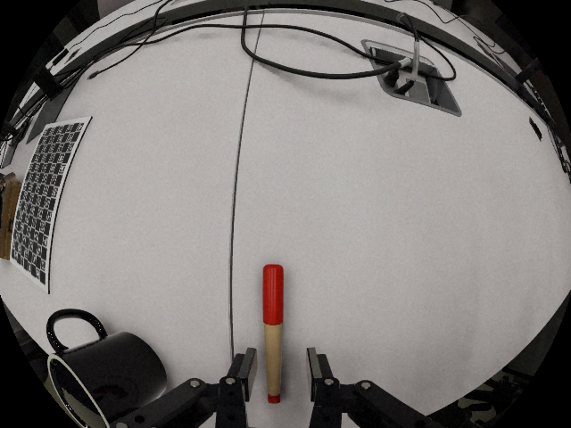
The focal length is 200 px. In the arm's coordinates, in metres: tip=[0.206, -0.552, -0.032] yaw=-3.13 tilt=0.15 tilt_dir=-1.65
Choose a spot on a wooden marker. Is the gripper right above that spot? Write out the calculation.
Wooden marker: at (276, 331)
Where the gripper would land: (281, 346)
Gap right in the image: about -0.005 m
Gap up in the image: about 0.016 m
Image right, in the arm's axes = (cos(yaw), sin(yaw)) = (cos(-3.13), sin(-3.13)) = (-1.000, -0.012)
Image up, in the arm's axes = (-sin(yaw), cos(yaw)) = (0.012, -1.000)
Move = gap right * image right + gap up * image up = -0.005 * (-1.000, -0.012) + 0.016 * (0.012, -1.000) = (0.005, -0.016) m
New position = tip + move = (0.206, -0.552) + (0.005, -0.016) = (0.211, -0.568) m
Distance to move = sqrt(0.005^2 + (-0.016)^2) = 0.017 m
Lined up (within 0.02 m)? 0.017 < 0.02, so yes
